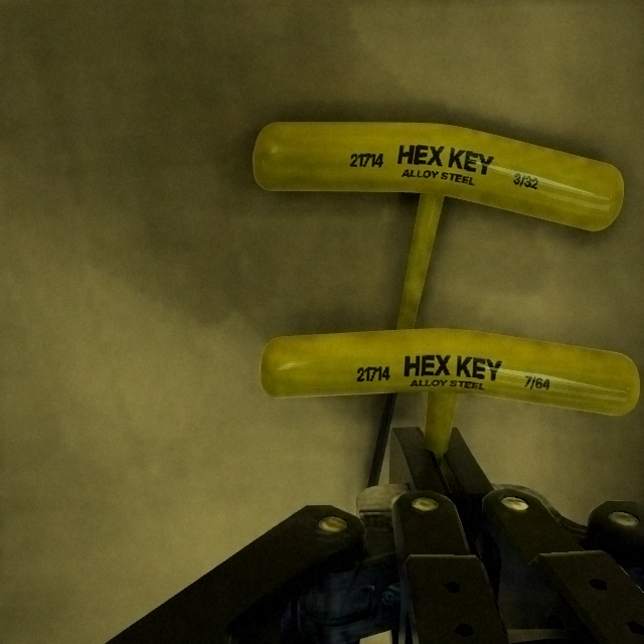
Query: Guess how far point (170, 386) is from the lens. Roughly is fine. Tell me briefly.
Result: It's about 18 centimeters away.
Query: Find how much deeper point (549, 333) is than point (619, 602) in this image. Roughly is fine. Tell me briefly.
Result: Around 8 centimeters, I think.
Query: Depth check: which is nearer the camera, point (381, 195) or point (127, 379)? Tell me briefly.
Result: It's point (381, 195).
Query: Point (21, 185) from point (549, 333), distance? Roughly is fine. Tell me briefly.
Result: The distance is about 14 centimeters.
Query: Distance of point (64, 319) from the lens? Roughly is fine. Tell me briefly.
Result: Close to 18 centimeters.
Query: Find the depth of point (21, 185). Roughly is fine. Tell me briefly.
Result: I'd estimate 16 centimeters.
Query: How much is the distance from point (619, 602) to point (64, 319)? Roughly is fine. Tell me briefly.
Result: Approximately 14 centimeters.
